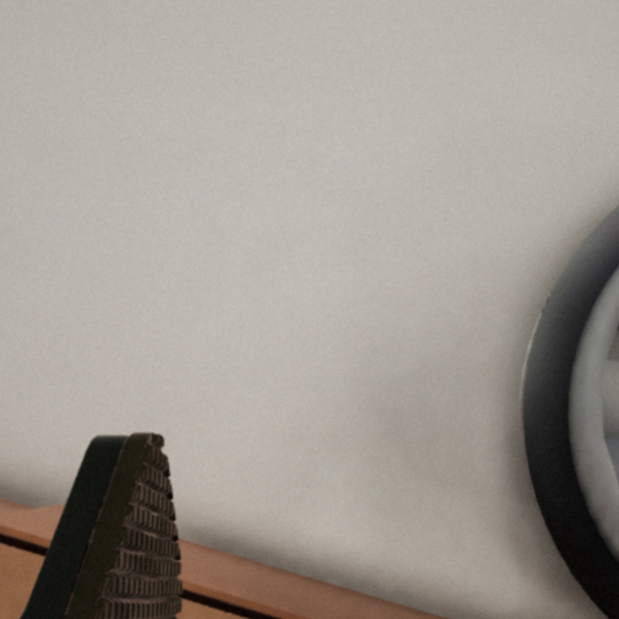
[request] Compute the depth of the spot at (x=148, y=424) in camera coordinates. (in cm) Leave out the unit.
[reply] 25.7
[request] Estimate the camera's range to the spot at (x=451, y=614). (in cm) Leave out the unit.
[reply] 24.1
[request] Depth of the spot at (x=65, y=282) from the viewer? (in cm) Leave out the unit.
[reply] 26.4
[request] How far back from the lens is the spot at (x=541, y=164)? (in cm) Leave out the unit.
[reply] 25.0
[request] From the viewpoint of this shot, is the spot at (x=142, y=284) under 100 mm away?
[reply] no
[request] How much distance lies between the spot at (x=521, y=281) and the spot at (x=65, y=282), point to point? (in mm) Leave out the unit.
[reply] 110
